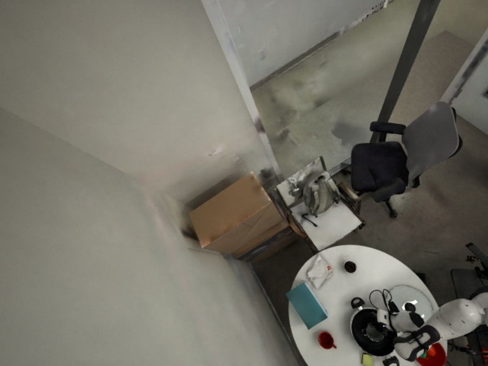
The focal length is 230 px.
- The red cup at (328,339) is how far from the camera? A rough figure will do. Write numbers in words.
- five feet
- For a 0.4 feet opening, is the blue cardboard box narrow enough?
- no
